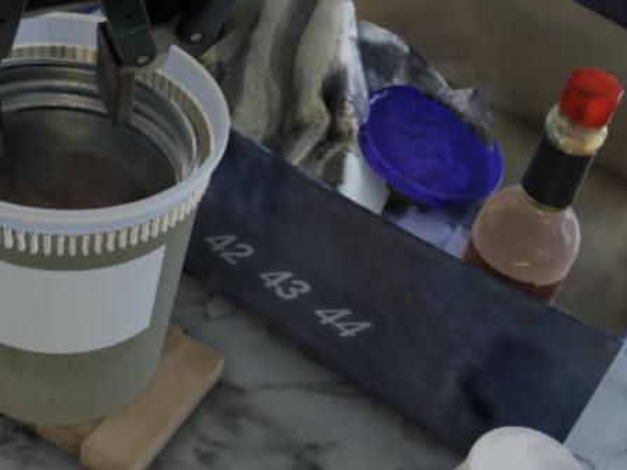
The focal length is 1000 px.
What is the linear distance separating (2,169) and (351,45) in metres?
0.203

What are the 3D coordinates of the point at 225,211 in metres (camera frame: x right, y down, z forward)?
(-0.041, -0.011, 0.469)

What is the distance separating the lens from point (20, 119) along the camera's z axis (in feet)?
1.349

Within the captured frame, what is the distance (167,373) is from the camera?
1.506 feet

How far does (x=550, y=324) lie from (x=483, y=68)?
318mm

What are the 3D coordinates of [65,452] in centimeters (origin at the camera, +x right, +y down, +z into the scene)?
(-10.6, 9.4, 43.9)

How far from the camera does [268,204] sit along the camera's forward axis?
1.457 feet

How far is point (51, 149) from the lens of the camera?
425mm

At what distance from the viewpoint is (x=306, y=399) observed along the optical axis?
0.481 metres

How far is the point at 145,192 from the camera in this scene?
0.426 metres

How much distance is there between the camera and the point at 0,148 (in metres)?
0.356

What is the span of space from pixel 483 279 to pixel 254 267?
12.9cm

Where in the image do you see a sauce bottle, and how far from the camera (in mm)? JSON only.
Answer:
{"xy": [537, 257], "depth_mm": 431}

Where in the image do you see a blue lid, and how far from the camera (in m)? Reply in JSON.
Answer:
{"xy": [439, 146], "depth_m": 0.541}

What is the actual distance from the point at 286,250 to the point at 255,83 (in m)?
0.138

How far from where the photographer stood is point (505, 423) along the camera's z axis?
1.442 feet
